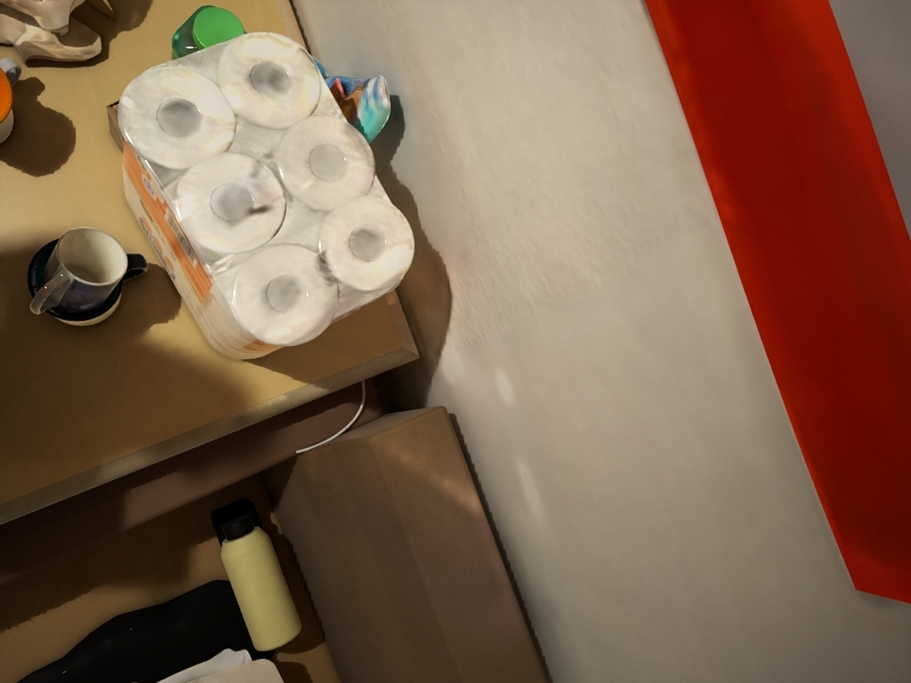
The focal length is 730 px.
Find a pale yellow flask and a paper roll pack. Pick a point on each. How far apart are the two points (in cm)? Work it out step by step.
Pale yellow flask: at (268, 630), depth ≈ 119.3 cm
Paper roll pack: at (233, 210), depth ≈ 76.9 cm
Difference in the image plane ≈ 61.4 cm
Depth difference = 119.3 − 76.9 = 42.4 cm
Total distance = √(difference in the image plane² + depth difference²) = √(61.4² + 42.4²) = 74.6 cm
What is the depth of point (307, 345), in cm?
108.2
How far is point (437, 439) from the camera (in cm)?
107.3
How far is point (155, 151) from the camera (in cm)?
74.4
